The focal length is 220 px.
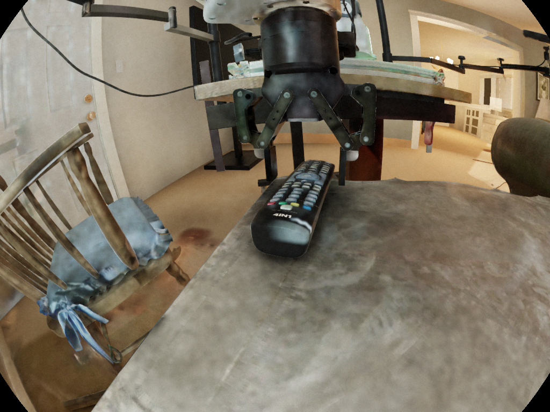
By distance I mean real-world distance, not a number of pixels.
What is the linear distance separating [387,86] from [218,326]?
0.44 meters

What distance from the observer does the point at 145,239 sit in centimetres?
43.5

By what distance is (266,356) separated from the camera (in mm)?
91

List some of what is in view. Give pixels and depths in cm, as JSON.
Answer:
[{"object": "rocking chair", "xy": [39, 165], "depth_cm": 18.1}, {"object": "black tv remote", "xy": [279, 228], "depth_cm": 14.6}]

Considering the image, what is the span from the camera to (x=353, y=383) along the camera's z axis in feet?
0.24

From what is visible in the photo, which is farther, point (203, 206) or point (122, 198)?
point (203, 206)

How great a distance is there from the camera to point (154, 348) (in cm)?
9.2

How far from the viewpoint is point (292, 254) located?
15.2 centimetres

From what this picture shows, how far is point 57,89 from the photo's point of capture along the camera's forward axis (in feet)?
2.62

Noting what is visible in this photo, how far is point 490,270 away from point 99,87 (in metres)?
2.01

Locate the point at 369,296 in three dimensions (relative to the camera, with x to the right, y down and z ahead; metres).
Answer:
(0.056, 0.055, 0.117)

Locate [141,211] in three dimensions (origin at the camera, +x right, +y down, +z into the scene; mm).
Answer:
(-418, 18, 608)

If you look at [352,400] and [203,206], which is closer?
[352,400]

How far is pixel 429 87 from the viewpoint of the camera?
33.2 centimetres

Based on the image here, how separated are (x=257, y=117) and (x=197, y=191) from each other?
159.1 centimetres

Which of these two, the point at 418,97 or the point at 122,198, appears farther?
the point at 122,198

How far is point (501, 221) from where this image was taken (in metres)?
0.15

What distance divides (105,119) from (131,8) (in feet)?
4.61
